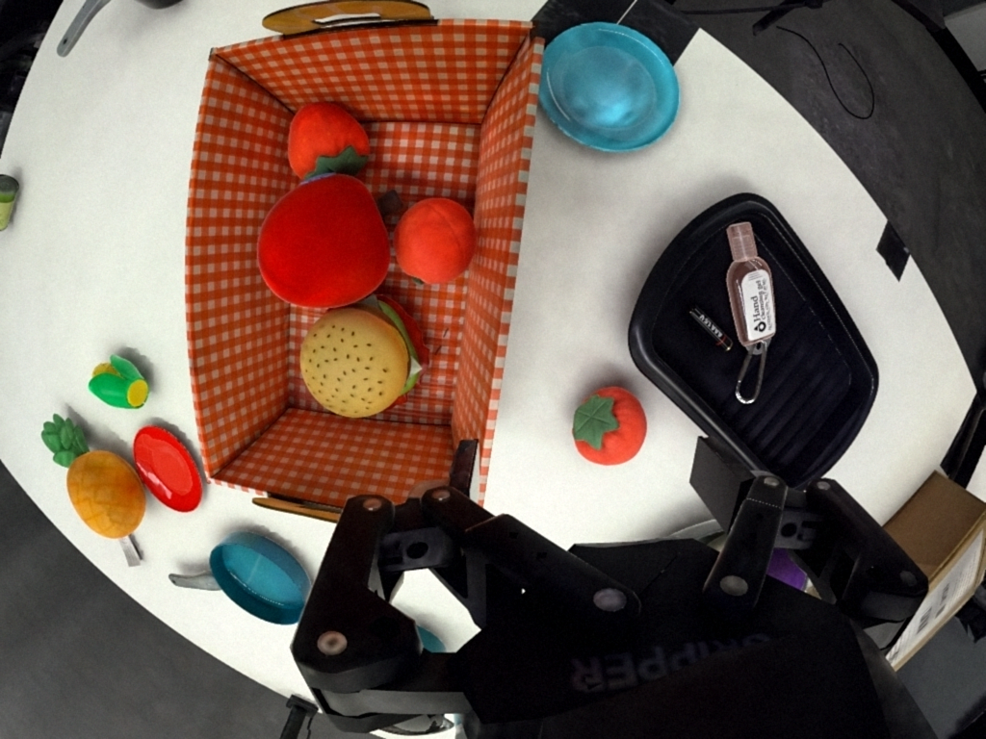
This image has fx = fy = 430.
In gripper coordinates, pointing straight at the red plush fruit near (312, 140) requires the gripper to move up.
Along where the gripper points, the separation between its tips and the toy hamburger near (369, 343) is 6.1 centimeters.
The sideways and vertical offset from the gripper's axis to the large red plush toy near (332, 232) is 12.0 centimeters to the left and 9.0 centimeters up.
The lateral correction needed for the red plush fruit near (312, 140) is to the left.
